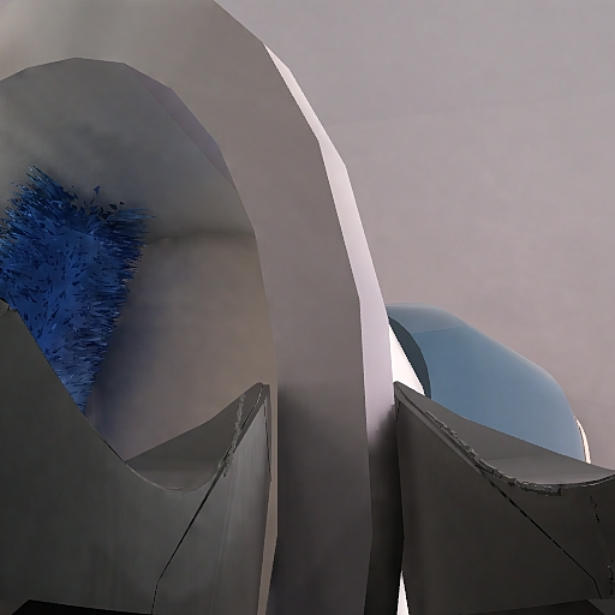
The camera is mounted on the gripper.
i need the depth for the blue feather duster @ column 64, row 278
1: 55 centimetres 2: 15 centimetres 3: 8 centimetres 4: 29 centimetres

4: 29 centimetres

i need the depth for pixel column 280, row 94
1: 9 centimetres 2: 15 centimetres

2: 15 centimetres

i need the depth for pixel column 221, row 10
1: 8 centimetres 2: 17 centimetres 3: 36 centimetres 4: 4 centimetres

2: 17 centimetres

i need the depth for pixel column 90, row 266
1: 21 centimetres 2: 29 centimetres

2: 29 centimetres

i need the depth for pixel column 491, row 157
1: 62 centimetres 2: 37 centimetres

1: 62 centimetres

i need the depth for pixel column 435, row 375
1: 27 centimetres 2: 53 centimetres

1: 27 centimetres

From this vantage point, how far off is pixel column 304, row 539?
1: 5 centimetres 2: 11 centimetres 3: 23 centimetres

2: 11 centimetres

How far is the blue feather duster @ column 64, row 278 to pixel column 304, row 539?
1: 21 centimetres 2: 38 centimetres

1: 21 centimetres

